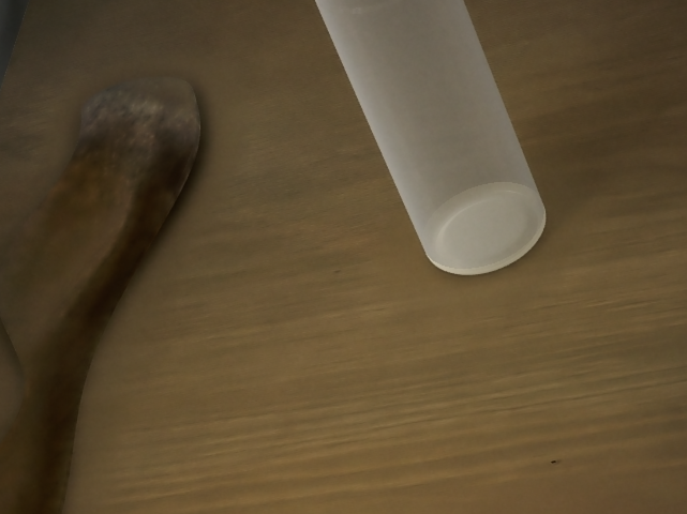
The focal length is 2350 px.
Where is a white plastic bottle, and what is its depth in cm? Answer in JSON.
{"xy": [408, 79], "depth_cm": 87.0}
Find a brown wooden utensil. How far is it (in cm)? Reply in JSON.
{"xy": [48, 324], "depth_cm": 100.5}
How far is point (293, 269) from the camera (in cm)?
98.0
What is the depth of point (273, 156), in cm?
104.3
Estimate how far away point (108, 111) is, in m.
1.105
